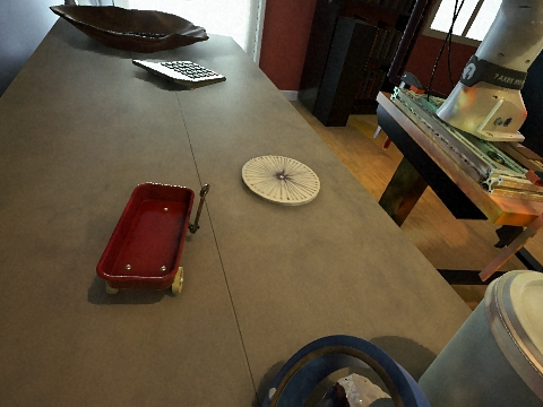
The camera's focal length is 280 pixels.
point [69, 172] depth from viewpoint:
33 centimeters
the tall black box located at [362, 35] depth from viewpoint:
197 centimeters
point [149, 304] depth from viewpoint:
23 centimeters
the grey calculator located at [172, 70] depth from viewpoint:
57 centimeters
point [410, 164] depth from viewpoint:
75 centimeters
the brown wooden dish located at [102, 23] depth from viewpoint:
69 centimeters
